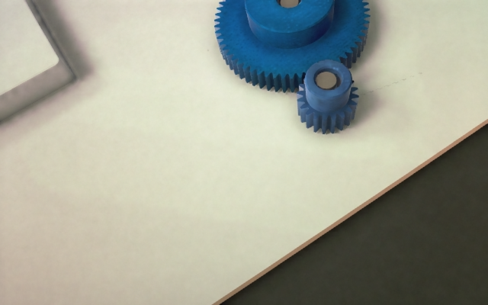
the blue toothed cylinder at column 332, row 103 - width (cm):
2
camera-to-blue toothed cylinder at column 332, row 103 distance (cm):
16
